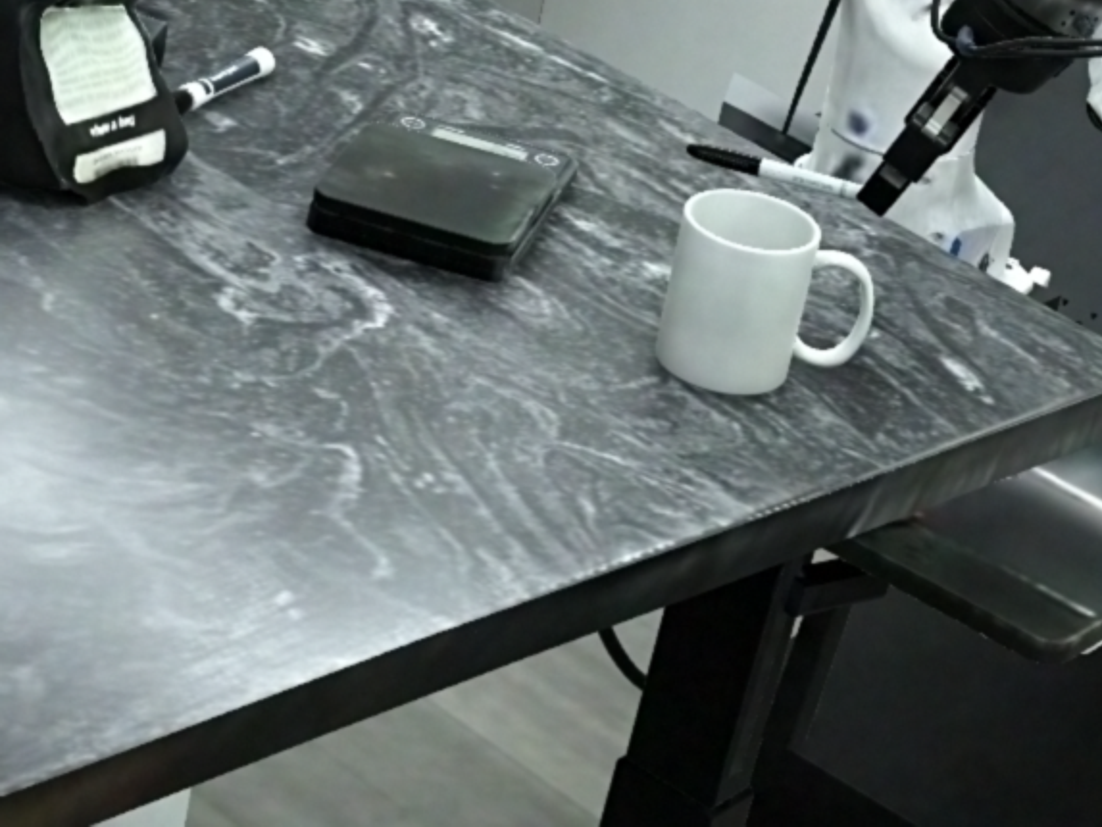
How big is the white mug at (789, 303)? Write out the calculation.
True span ≈ 12.2 cm
Edge pixels: (669, 278), (870, 320)
Apparent span = √((870 − 669)² + (320 − 278)²) = 205 px
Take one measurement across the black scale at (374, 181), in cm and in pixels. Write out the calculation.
True span ≈ 13.4 cm
Edge pixels: (332, 165), (543, 223)
Apparent span = √((543 − 332)² + (223 − 165)²) = 219 px
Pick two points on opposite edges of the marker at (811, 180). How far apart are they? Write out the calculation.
True span ≈ 6.5 cm
Edge pixels: (759, 167), (857, 193)
Apparent span = √((857 − 759)² + (193 − 167)²) = 101 px
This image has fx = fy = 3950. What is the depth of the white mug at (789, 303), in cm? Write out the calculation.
Distance from the camera = focal length × true span / apparent span = 3950 × 12.2 / 205 = 235.1 cm
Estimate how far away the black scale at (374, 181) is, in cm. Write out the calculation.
Distance from the camera = focal length × true span / apparent span = 3950 × 13.4 / 219 = 241.7 cm
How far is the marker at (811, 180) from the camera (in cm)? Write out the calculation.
Distance from the camera = focal length × true span / apparent span = 3950 × 6.5 / 101 = 254.2 cm
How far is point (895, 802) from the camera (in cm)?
335.9
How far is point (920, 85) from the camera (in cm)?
271.2
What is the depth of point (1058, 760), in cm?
347.2
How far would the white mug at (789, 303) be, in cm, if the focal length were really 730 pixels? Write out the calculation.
Distance from the camera = focal length × true span / apparent span = 730 × 12.2 / 205 = 43.4 cm
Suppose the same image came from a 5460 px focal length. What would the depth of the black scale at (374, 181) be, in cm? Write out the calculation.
Distance from the camera = focal length × true span / apparent span = 5460 × 13.4 / 219 = 334.1 cm
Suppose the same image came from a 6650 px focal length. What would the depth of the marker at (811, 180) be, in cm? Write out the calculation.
Distance from the camera = focal length × true span / apparent span = 6650 × 6.5 / 101 = 428.0 cm
